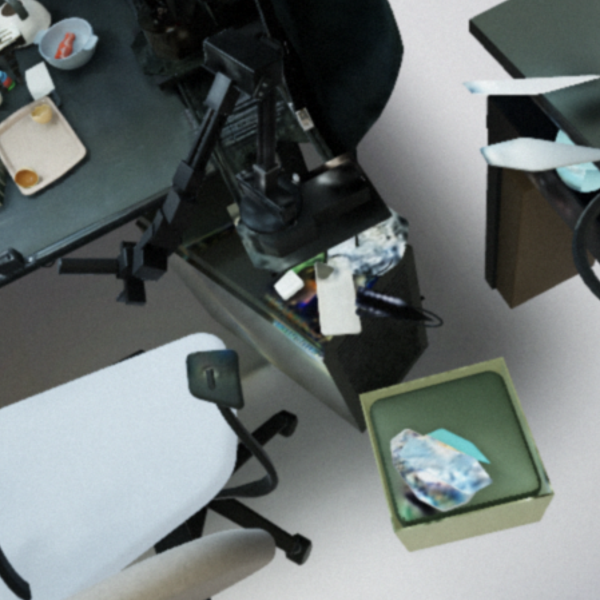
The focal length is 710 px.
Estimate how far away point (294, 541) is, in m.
1.60
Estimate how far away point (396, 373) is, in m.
1.70
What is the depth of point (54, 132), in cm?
145.4
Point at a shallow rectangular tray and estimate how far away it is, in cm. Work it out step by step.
Location: (32, 139)
Endpoints: (5, 165), (67, 124)
Size in the image = √((67 − 5)² + (165 − 124)²) = 74 px
True size ≈ 14.8 cm
Depth = focal length × true size ÷ size in the image = 710 × 14.8 ÷ 74 = 142.0 cm
